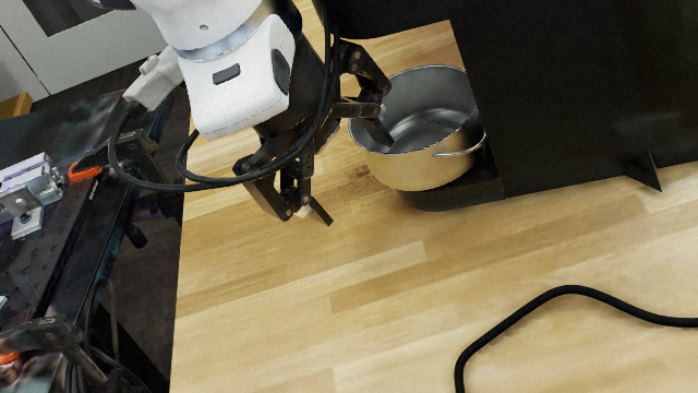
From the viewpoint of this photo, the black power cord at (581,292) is 66.5 cm away.
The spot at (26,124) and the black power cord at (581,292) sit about 80.9 cm from each other.
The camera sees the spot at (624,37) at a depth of 65.5 cm.
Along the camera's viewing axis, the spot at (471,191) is 77.6 cm out.
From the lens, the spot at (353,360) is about 71.3 cm away.
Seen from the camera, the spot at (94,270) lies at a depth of 89.8 cm.
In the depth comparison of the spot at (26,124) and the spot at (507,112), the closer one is the spot at (507,112).
